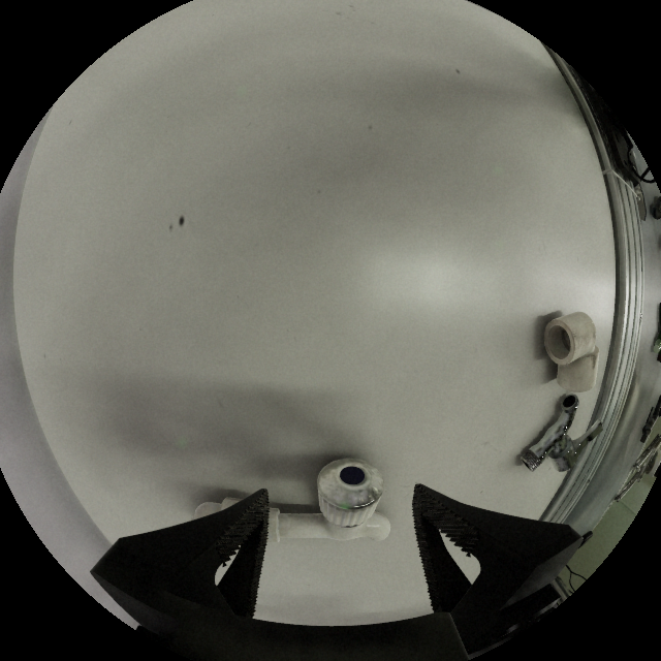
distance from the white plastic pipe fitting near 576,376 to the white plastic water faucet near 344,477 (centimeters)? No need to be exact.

18 cm

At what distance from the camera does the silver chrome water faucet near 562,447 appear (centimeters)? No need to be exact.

13 cm

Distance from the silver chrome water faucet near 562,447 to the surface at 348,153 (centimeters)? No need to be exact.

29 cm

